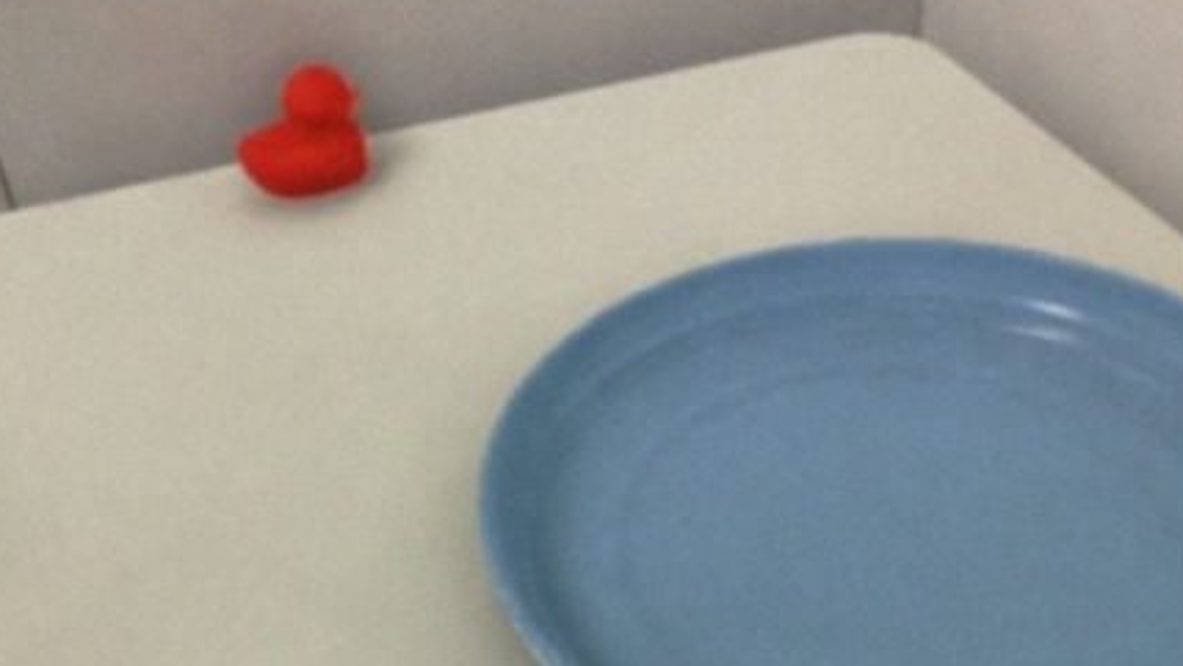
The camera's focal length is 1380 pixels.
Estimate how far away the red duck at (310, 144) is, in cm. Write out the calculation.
Actual size ≈ 5.4 cm
Edge pixels: (271, 195), (357, 85)
Size in pixels = √((357 − 271)² + (195 − 85)²) = 140 px
Depth = focal length × actual size / size in pixels = 1380 × 5.4 / 140 = 53.2 cm
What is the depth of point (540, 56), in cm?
58.3
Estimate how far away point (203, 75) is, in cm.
55.4
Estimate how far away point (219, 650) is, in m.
0.34
